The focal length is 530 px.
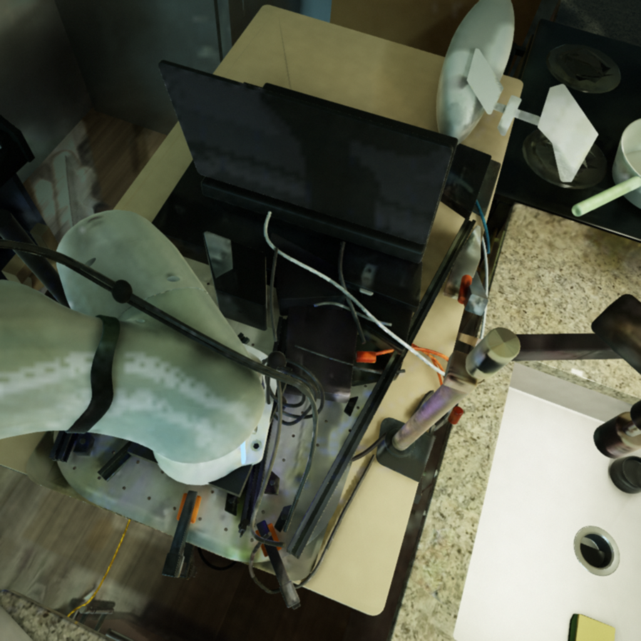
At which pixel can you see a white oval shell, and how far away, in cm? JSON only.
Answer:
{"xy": [477, 39], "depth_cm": 118.7}

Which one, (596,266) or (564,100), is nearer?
(564,100)

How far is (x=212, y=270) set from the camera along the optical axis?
85.2 cm

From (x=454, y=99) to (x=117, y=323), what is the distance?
947 mm

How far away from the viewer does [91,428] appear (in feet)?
1.286

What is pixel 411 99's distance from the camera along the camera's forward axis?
122.8 centimetres

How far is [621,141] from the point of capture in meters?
1.210

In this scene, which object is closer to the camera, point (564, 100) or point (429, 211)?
point (429, 211)

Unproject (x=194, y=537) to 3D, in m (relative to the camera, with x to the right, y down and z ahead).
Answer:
(-0.177, 0.304, 0.740)

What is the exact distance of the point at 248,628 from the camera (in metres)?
1.511

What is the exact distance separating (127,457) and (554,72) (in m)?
1.462

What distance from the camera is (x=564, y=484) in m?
1.064

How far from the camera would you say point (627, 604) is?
96.5 cm

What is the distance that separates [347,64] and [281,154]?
0.636 meters

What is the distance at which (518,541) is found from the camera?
3.296ft

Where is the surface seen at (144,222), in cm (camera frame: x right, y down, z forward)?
(-16.2, -9.0, 48.5)

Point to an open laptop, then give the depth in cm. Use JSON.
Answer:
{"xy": [350, 200], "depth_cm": 81.1}

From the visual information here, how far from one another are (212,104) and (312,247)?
0.975 ft

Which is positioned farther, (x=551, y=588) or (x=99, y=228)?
(x=551, y=588)
